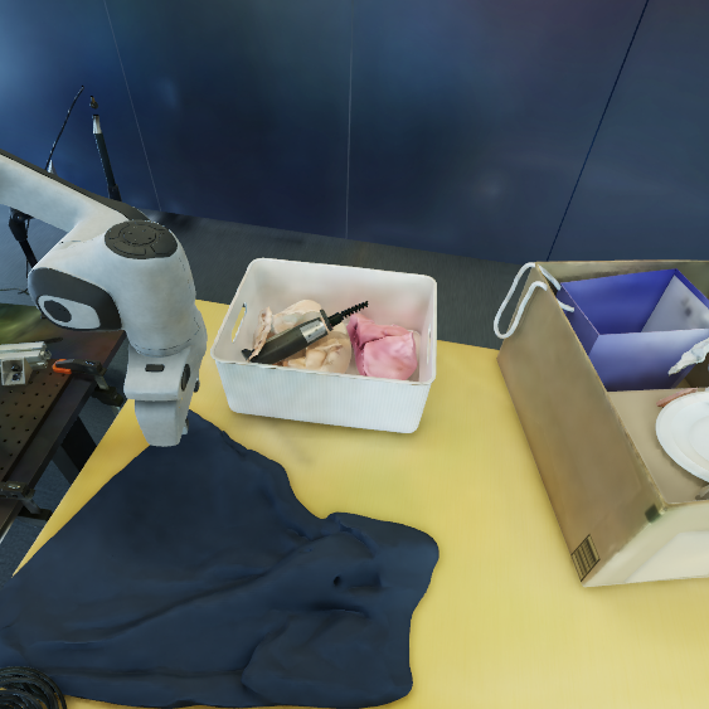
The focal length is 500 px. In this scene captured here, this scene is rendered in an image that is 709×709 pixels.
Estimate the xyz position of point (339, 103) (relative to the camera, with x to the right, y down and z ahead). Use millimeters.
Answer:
(-65, -1117, 2178)

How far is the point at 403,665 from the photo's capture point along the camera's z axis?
0.695 metres

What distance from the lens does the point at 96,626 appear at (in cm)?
71.2

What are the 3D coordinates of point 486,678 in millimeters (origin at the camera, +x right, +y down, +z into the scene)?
(179, 433, 698)

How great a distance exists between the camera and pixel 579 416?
759 millimetres

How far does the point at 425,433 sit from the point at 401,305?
286 millimetres

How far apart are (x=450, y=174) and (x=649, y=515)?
200.2 centimetres

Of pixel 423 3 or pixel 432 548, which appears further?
pixel 423 3

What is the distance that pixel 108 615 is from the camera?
720 mm

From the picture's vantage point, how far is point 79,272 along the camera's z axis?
1.766ft

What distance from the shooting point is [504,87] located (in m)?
1.995

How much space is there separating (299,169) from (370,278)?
5.377 feet

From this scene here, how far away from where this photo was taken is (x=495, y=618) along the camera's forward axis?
2.448ft

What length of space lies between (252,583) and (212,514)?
0.463 feet

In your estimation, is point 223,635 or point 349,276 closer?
point 223,635

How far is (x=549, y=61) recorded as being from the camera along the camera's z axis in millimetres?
1893

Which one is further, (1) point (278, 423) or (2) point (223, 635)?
(1) point (278, 423)
